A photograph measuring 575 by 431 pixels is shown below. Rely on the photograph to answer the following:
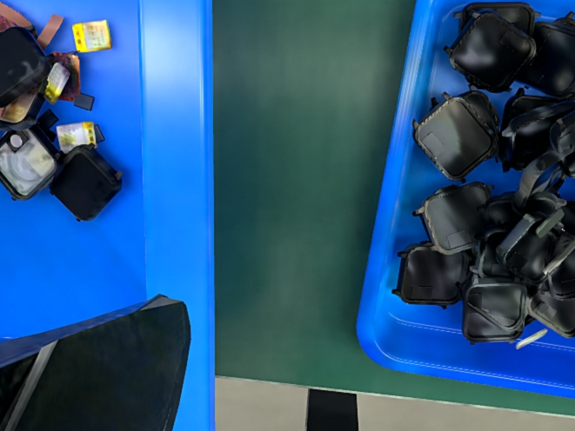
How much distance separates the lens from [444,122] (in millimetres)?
325

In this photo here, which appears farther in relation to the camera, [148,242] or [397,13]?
[397,13]

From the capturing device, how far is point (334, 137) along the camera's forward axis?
35.5cm

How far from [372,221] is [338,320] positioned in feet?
0.233

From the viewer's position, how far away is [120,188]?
1.168 ft

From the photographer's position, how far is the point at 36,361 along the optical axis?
0.064 metres

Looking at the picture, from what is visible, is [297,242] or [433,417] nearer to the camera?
[297,242]

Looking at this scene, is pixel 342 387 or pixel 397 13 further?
pixel 342 387

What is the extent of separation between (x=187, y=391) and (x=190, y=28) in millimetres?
156

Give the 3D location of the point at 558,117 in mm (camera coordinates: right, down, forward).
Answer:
(148, -53, 306)

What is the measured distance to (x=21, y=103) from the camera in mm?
339

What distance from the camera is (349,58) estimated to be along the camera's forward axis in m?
0.341

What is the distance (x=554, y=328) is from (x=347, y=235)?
0.137 metres

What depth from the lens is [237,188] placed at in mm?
369

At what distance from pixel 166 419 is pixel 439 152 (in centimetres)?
26.0

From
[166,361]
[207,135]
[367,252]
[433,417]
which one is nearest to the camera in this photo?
[166,361]

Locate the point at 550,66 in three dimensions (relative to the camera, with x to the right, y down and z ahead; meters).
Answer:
(0.148, -0.084, 0.314)

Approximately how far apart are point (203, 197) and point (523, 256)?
19.1 cm

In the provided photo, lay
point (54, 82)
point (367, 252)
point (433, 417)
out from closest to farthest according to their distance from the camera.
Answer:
point (54, 82)
point (367, 252)
point (433, 417)

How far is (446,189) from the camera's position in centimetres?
34.2

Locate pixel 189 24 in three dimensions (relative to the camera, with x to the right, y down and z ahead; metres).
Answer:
(-0.038, -0.074, 0.222)

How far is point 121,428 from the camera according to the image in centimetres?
8.3

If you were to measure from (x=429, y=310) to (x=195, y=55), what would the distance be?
0.236 m
